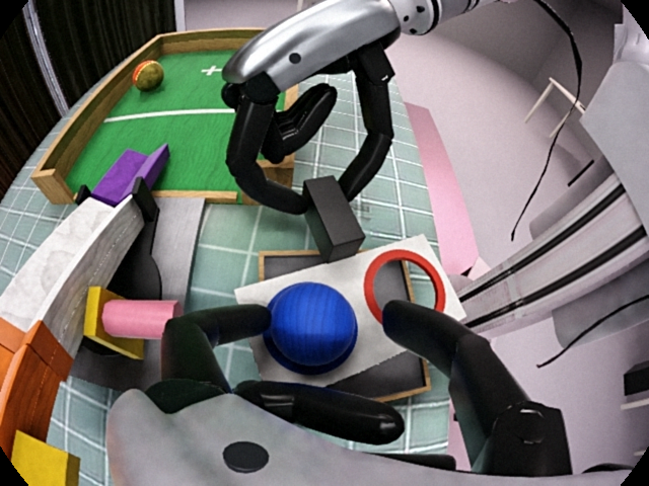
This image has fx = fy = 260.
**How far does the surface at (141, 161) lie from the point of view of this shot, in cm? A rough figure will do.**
23

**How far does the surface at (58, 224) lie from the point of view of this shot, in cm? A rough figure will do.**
19

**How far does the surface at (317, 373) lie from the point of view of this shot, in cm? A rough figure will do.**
12

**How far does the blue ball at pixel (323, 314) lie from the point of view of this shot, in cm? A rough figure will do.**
11

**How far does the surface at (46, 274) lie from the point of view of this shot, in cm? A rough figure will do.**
9

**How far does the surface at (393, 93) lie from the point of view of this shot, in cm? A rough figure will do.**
40

